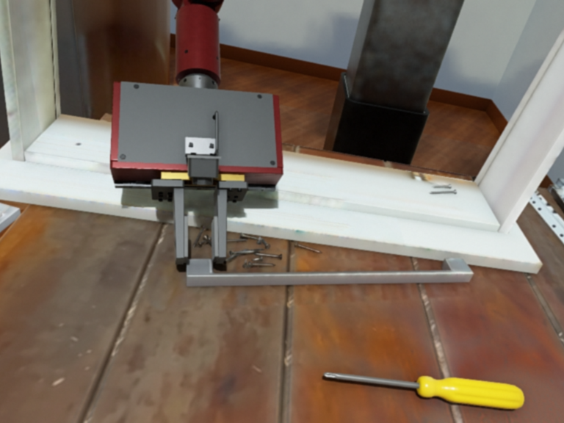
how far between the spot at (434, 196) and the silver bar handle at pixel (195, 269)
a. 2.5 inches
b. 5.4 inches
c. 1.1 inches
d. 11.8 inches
d.
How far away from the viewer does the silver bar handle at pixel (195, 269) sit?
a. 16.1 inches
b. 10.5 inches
a.
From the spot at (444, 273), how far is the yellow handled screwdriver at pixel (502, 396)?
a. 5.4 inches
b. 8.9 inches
a.
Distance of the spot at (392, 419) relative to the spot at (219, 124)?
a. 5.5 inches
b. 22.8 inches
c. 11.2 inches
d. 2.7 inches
c.
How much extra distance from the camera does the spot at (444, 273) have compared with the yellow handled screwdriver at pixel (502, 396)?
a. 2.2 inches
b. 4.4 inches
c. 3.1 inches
b.
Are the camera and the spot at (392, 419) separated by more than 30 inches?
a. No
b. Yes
a.
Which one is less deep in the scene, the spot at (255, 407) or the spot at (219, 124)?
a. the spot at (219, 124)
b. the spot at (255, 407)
b.
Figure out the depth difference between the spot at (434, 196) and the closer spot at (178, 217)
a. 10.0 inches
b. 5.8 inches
b.
